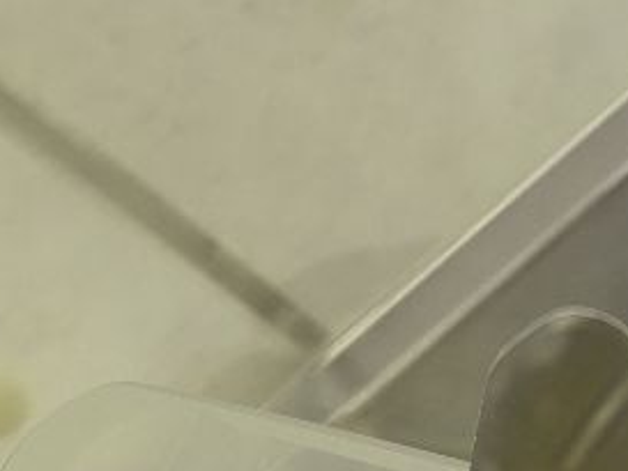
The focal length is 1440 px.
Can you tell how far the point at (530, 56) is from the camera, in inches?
14.0
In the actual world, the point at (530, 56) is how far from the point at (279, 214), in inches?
2.9
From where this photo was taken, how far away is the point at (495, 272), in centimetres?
36.7
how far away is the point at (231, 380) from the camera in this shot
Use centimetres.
38.3
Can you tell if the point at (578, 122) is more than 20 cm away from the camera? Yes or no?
yes
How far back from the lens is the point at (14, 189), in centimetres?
33.0
